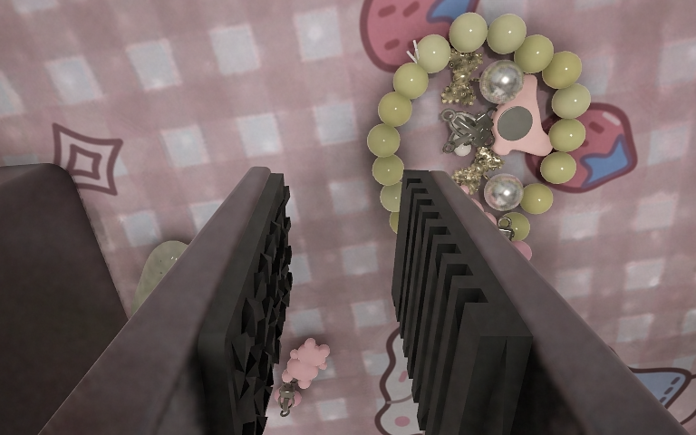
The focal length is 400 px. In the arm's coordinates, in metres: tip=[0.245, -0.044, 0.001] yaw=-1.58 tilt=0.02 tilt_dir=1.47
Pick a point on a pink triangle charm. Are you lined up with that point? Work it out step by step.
Pink triangle charm: pixel (517, 130)
Where the gripper would land: (346, 142)
Error right in the picture ≈ 0.050 m
Error up in the picture ≈ 0.006 m
Picture right, in the arm's axes = (cos(yaw), sin(yaw)) = (cos(-1.58), sin(-1.58)) = (-0.009, -1.000)
Picture up, in the arm's axes = (-sin(yaw), cos(yaw)) = (1.000, -0.009)
Move = error right × picture right + error up × picture up = 0.050 × (-0.009, -1.000) + 0.006 × (1.000, -0.009) = (0.006, -0.050) m
New position = tip + move = (0.245, -0.044) + (0.006, -0.050) = (0.251, -0.094) m
Length of the move = √(0.006² + (-0.050)²) = 0.050 m
Lined up (within 0.02 m)? 0.050 ≥ 0.02, so no
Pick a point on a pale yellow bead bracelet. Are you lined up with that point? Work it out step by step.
Pale yellow bead bracelet: pixel (566, 105)
Where the gripper would land: (346, 142)
Error right in the picture ≈ 0.061 m
Error up in the picture ≈ 0.015 m
Picture right, in the arm's axes = (cos(yaw), sin(yaw)) = (cos(-1.58), sin(-1.58)) = (-0.009, -1.000)
Picture up, in the arm's axes = (-sin(yaw), cos(yaw)) = (1.000, -0.009)
Move = error right × picture right + error up × picture up = 0.061 × (-0.009, -1.000) + 0.015 × (1.000, -0.009) = (0.014, -0.061) m
New position = tip + move = (0.245, -0.044) + (0.014, -0.061) = (0.259, -0.105) m
Length of the move = √(0.014² + (-0.061)²) = 0.063 m
Lined up (within 0.02 m)? 0.063 ≥ 0.02, so no
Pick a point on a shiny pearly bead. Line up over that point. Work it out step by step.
Shiny pearly bead: pixel (500, 81)
Where the gripper would land: (346, 142)
Error right in the picture ≈ 0.040 m
Error up in the picture ≈ 0.020 m
Picture right, in the arm's axes = (cos(yaw), sin(yaw)) = (cos(-1.58), sin(-1.58)) = (-0.009, -1.000)
Picture up, in the arm's axes = (-sin(yaw), cos(yaw)) = (1.000, -0.009)
Move = error right × picture right + error up × picture up = 0.040 × (-0.009, -1.000) + 0.020 × (1.000, -0.009) = (0.020, -0.040) m
New position = tip + move = (0.245, -0.044) + (0.020, -0.040) = (0.265, -0.084) m
Length of the move = √(0.020² + (-0.040)²) = 0.045 m
Already lined up (within 0.02 m)? 0.045 ≥ 0.02, so no
